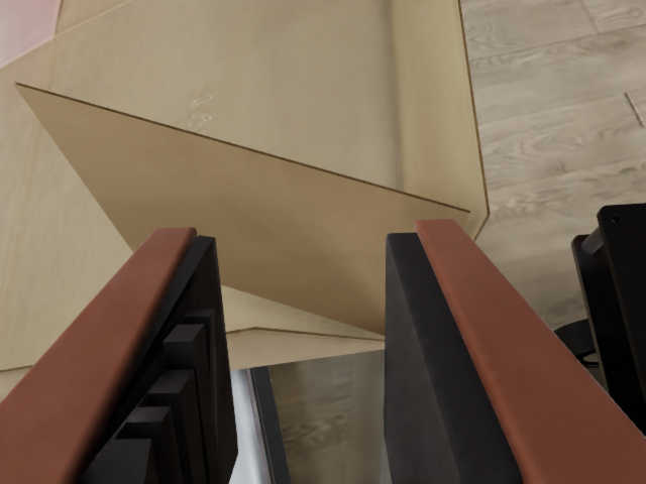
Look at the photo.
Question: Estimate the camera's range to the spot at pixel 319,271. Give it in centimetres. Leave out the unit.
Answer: 12.7

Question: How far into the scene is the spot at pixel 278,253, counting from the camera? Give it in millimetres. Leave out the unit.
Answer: 125

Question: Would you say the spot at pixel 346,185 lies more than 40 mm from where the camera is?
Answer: yep

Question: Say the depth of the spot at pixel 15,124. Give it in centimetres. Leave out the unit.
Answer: 27.4

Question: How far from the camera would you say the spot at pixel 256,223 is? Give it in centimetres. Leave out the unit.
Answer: 11.5

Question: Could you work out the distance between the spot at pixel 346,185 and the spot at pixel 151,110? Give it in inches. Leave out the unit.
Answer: 6.3

